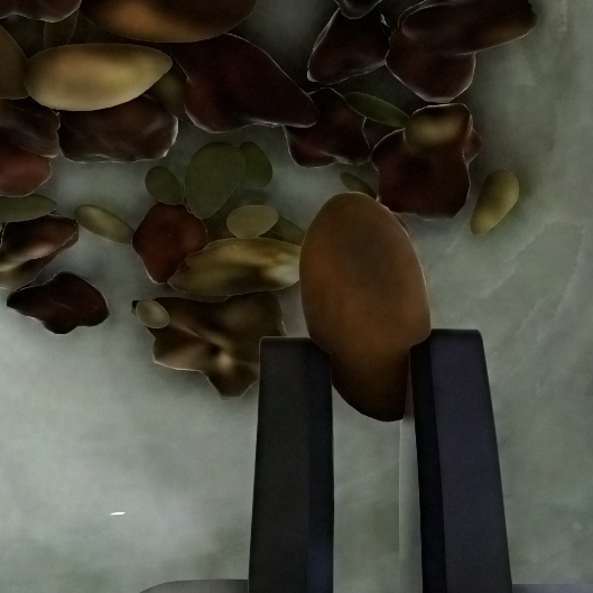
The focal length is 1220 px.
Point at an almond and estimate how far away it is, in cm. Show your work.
Location: (355, 325)
Endpoints: (305, 317), (428, 297)
Size in the image = sqrt((428 - 305)^2 + (317 - 297)^2) = 125 px
Physical size ≈ 1.1 cm
Depth = focal length * physical size / size in the image = 1220 * 1.1 / 125 = 10.7 cm
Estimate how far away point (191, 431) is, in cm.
19.6
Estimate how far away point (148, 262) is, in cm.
18.2
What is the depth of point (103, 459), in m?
0.20
